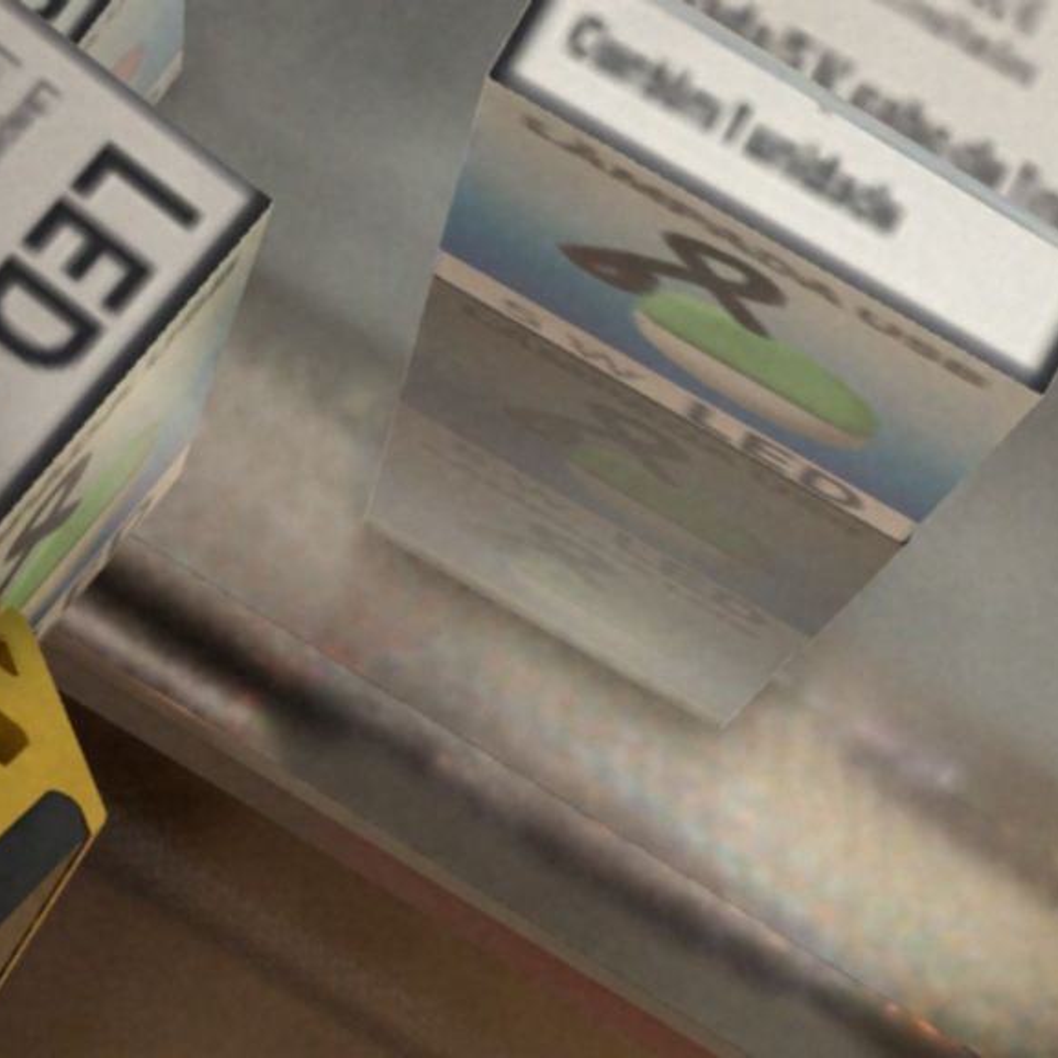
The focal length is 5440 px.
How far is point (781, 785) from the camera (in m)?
0.779
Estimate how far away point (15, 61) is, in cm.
50.4
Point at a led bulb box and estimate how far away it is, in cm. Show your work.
Location: (546, 447)
Endpoints: (410, 352), (859, 593)
Size in pixels = √((859 − 410)² + (593 − 352)²) = 510 px
Actual size ≈ 6.0 cm
Depth = focal length × actual size / size in pixels = 5440 × 6.0 / 510 = 64.0 cm
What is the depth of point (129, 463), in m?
0.547
